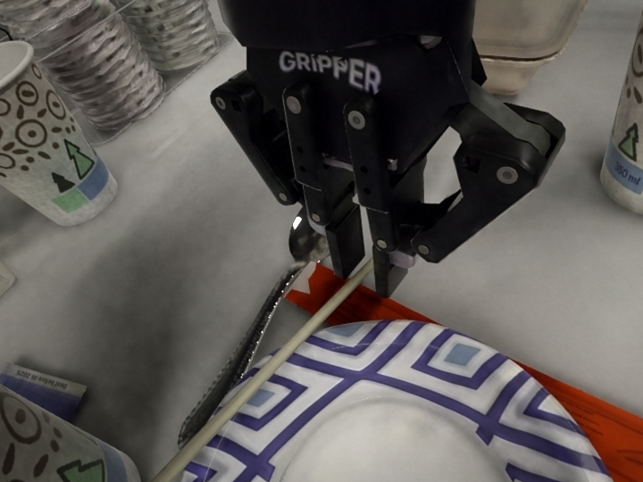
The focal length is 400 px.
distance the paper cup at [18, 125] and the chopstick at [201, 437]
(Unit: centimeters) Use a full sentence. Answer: In the real scene, the paper cup at [18, 125] and the chopstick at [201, 437] are separated by 24.0 cm, point to point.
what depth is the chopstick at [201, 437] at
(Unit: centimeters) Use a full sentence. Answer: Relative to the camera, the chopstick at [201, 437] sits at a depth of 13.8 cm.
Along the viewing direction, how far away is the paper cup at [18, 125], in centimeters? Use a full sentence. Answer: Relative to the camera, the paper cup at [18, 125] sits at a depth of 25.7 cm.
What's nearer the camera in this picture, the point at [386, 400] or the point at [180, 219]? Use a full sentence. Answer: In this photo, of the point at [386, 400] and the point at [180, 219], the one closer to the camera is the point at [386, 400].
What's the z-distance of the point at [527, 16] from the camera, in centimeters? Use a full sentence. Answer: Measured from the camera, the point at [527, 16] is 25.2 cm away.
